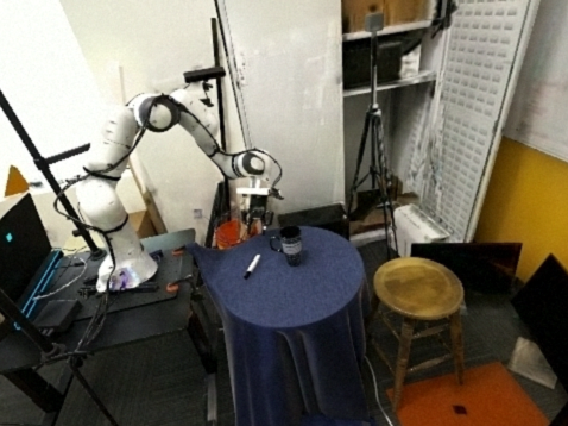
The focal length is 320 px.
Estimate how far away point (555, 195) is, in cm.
155.4
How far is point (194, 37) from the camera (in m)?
1.802
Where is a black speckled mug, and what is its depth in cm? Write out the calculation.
Pixel: (290, 251)
Endpoints: (286, 226), (286, 262)
Size in the image = 262 - 226 = 36 px
Physical size: about 15.1 cm
Depth = focal length * physical size / size in the image = 320 * 15.1 / 36 = 134.2 cm
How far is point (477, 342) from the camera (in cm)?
172.6
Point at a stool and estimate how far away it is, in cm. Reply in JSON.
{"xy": [430, 293], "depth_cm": 129.0}
